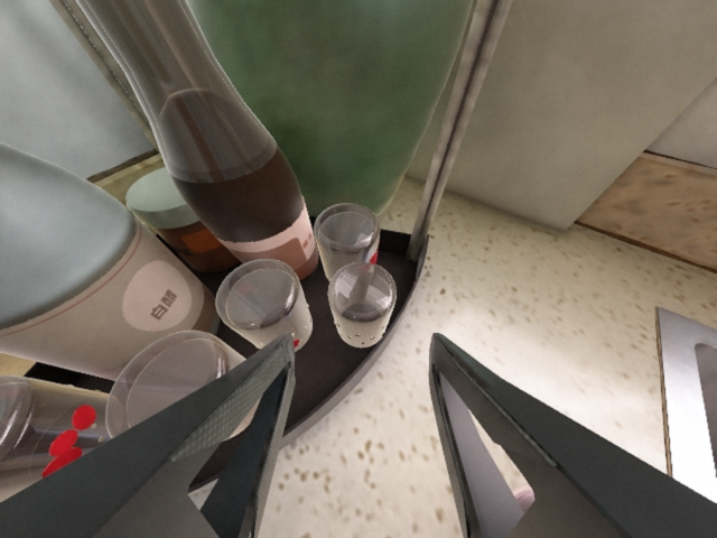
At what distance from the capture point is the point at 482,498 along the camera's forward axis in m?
0.065

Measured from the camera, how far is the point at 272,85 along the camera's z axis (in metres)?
0.137

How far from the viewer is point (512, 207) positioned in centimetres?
29.6

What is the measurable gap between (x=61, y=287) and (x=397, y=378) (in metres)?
0.200

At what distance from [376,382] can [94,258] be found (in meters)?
0.186

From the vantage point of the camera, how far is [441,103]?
267 mm

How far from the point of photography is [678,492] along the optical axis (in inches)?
1.31

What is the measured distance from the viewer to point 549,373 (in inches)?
7.42

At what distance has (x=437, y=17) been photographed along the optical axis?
12.7 centimetres

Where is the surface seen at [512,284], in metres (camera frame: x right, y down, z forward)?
(0.163, 0.016, 0.239)

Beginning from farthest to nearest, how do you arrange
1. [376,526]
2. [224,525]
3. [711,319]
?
[711,319], [376,526], [224,525]

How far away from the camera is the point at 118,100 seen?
0.202 meters

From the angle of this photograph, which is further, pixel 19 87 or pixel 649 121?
pixel 649 121

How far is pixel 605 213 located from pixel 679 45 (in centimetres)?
15.3

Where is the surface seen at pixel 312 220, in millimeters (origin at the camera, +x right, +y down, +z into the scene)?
(-49, -51, 238)

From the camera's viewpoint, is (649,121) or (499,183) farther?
(499,183)

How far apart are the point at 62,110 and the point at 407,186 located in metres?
0.347

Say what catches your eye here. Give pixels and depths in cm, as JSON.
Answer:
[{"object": "clear drinking glass", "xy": [258, 286], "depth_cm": 14.6}, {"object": "dark brown bottle", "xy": [208, 123], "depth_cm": 8.7}, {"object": "small glass", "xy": [359, 284], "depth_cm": 15.4}]
